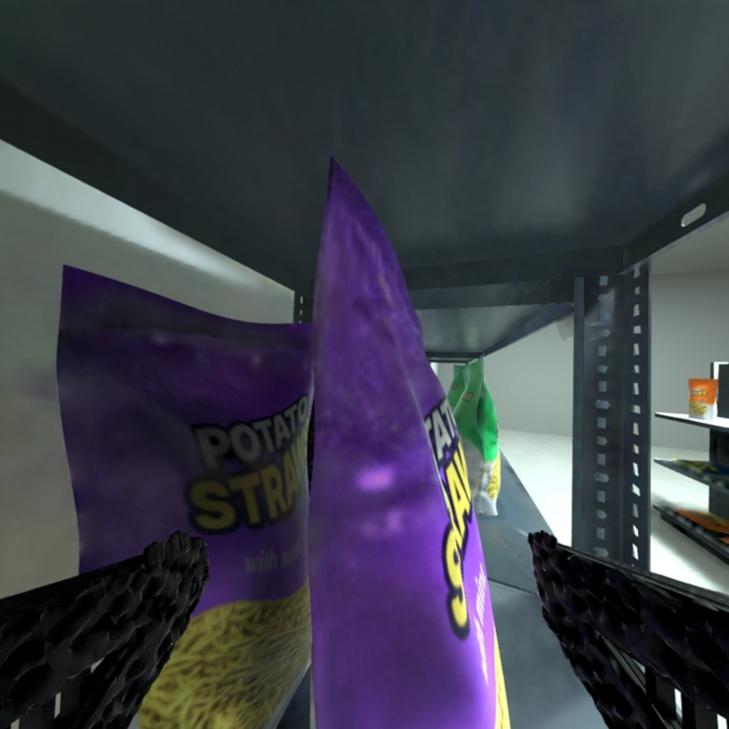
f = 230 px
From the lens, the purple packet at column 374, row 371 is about 68 millimeters away.
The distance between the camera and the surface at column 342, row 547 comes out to 64 millimeters.
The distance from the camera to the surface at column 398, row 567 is 68 millimeters.
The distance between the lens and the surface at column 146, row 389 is 102 millimeters.
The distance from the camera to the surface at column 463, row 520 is 120 millimeters.
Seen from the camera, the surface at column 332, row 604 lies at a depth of 62 millimeters.
